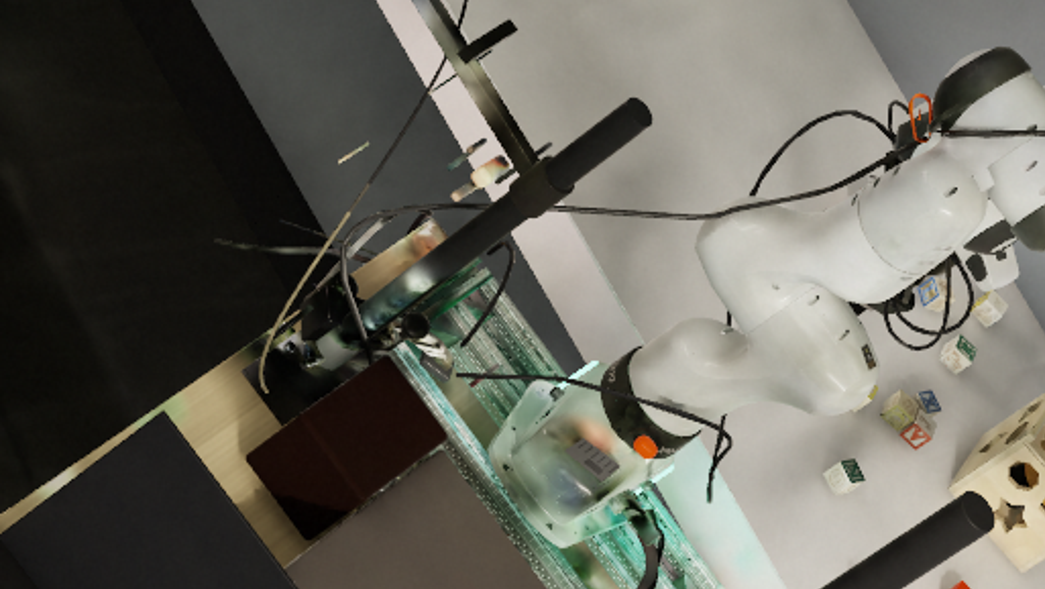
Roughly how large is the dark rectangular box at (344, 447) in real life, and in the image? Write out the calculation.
Real size ≈ 19.6 cm
Opposite edges: (275, 500), (417, 393)
Size in pixels = √((417 − 275)² + (500 − 393)²) = 178 px
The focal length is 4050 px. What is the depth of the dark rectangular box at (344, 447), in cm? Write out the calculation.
Distance = focal length × real size / size in pixels = 4050 × 19.6 / 178 = 446.0 cm
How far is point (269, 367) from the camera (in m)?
4.266
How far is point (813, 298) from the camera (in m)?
4.272
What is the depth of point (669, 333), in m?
4.365
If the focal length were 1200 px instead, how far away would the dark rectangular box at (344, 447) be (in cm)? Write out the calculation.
Distance = focal length × real size / size in pixels = 1200 × 19.6 / 178 = 132.1 cm
